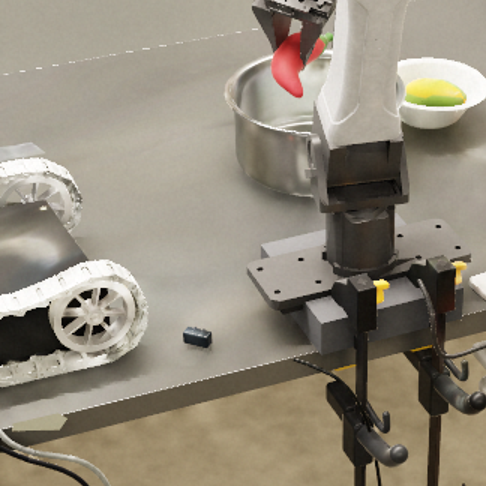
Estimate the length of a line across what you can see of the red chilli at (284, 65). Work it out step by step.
Real span ≈ 3.1 cm
Opposite edges: (271, 65), (302, 65)
Span in the image = 302 - 271 = 31 px
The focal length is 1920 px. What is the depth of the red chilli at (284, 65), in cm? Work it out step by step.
Distance = focal length · real span / span in the image = 1920 · 3.1 / 31 = 192.0 cm
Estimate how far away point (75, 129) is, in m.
2.027
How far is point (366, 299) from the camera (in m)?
1.654
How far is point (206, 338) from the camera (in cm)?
169.3
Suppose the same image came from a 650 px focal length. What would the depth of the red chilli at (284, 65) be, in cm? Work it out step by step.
Distance = focal length · real span / span in the image = 650 · 3.1 / 31 = 65.0 cm
